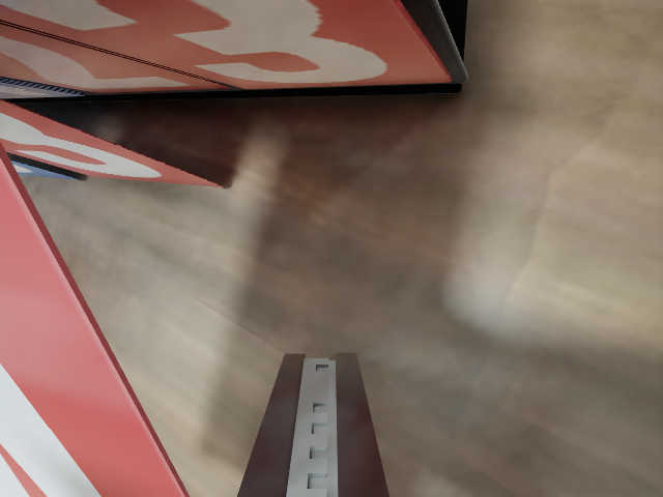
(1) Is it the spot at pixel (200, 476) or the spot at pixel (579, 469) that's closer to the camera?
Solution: the spot at pixel (579, 469)
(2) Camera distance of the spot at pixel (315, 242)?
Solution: about 6.0 inches
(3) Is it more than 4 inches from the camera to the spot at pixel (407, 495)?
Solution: yes
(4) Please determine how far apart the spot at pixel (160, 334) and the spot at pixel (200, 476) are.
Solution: about 2.3 inches
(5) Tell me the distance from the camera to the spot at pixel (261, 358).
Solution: about 6.0 inches
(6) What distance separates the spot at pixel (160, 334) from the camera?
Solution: about 6.8 inches
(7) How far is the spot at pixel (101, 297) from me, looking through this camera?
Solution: about 7.4 inches
